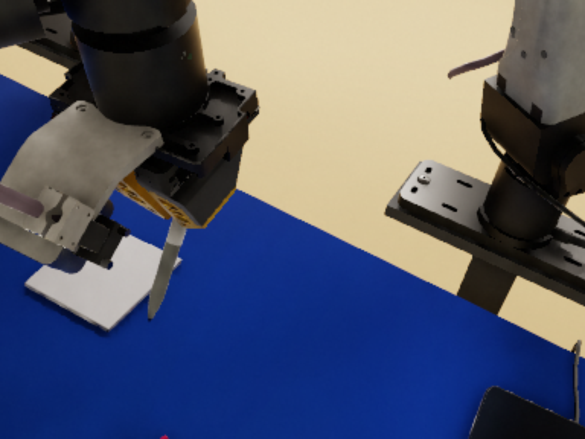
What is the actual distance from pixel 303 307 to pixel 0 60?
6.171 feet

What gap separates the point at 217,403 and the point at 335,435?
0.08 metres

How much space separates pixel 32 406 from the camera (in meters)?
0.42

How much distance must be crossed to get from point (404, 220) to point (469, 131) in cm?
156.3

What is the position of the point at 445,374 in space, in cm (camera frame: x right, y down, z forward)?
(10.8, 10.9, 46.8)

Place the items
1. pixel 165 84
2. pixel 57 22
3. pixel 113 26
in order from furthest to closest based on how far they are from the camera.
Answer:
pixel 57 22, pixel 165 84, pixel 113 26

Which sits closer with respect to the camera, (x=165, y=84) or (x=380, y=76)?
(x=165, y=84)

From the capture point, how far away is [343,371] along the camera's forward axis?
461 millimetres

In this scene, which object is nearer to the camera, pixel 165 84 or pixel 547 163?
pixel 165 84

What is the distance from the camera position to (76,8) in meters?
0.28

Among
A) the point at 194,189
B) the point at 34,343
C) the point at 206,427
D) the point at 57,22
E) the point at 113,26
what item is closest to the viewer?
the point at 113,26

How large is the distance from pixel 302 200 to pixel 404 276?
121.5 centimetres

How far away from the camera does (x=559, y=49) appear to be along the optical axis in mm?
414

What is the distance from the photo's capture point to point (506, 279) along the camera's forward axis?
1.945ft

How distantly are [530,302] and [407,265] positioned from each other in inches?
11.81

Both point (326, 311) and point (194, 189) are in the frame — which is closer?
point (194, 189)

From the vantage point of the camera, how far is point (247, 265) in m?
0.52

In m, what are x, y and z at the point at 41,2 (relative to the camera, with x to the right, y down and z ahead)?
(-0.100, -0.086, 0.269)

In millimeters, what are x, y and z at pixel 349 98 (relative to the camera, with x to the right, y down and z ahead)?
(182, -385, 2124)

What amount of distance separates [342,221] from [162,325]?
1.25 meters

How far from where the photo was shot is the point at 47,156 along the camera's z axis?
314 millimetres

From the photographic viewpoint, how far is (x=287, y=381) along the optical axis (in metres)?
0.45

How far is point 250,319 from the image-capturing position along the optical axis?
485 millimetres
